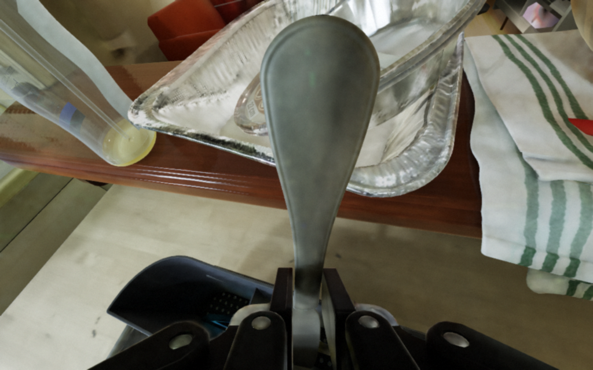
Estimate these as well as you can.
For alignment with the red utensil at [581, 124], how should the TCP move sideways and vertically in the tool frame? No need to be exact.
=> right 21 cm, then up 9 cm
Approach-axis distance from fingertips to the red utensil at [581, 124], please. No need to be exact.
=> about 7 cm
